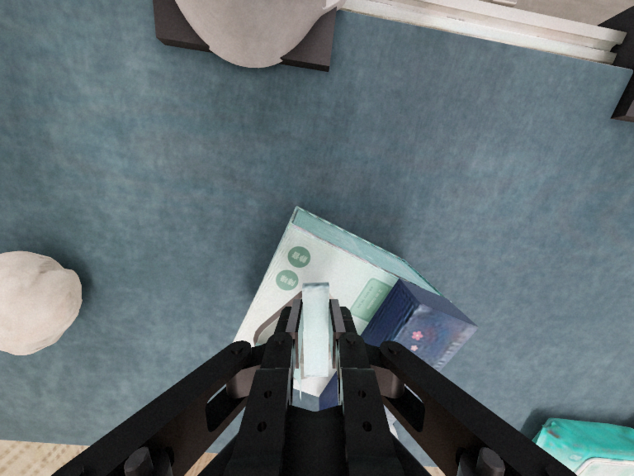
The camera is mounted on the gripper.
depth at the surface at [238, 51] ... 0.184 metres
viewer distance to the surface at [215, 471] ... 0.049 metres
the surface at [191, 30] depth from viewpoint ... 0.187 metres
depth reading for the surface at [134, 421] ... 0.059 metres
